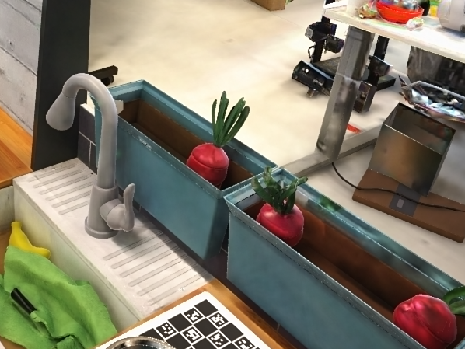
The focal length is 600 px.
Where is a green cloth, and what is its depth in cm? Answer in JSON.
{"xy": [50, 326], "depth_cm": 76.7}
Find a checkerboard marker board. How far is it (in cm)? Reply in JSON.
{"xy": [201, 325], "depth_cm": 65.7}
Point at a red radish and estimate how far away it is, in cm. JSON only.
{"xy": [214, 163], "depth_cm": 72.5}
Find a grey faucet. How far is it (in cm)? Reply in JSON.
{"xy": [55, 118], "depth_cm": 81.5}
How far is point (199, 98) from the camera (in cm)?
248.2
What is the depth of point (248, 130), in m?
2.286
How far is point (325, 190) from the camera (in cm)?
198.9
